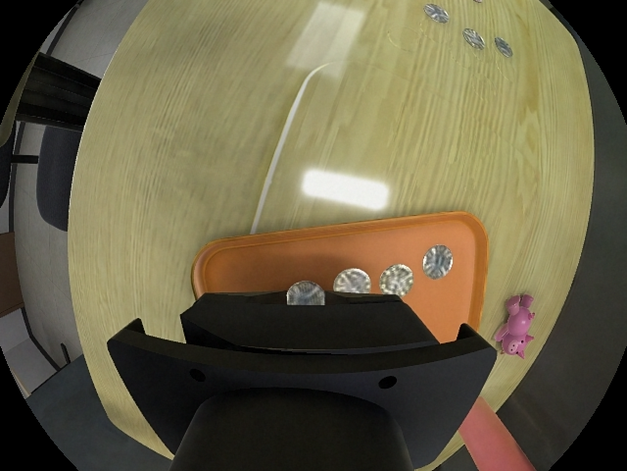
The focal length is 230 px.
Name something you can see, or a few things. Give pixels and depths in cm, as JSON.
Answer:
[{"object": "silver coin", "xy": [441, 263], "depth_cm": 14.4}, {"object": "pink pig toy", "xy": [511, 339], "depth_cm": 14.3}]

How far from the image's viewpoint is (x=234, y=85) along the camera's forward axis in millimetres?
130

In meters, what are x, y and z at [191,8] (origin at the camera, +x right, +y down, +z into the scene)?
(-0.113, -0.210, 0.114)

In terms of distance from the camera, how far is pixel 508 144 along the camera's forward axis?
0.133 m

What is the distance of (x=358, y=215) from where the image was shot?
144 mm

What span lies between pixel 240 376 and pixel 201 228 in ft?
0.427

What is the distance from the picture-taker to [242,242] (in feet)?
0.461

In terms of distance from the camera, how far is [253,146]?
138 millimetres

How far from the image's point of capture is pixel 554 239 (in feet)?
0.477

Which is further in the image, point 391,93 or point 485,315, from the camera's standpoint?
point 485,315

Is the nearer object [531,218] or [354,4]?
[354,4]

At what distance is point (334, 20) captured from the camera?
120 mm

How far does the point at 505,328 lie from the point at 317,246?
0.650 feet

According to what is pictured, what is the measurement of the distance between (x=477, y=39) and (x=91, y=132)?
37.7 centimetres

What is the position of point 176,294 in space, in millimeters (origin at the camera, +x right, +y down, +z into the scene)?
(-108, 47, 155)

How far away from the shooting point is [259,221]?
14.5 centimetres

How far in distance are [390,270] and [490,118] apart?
152 mm
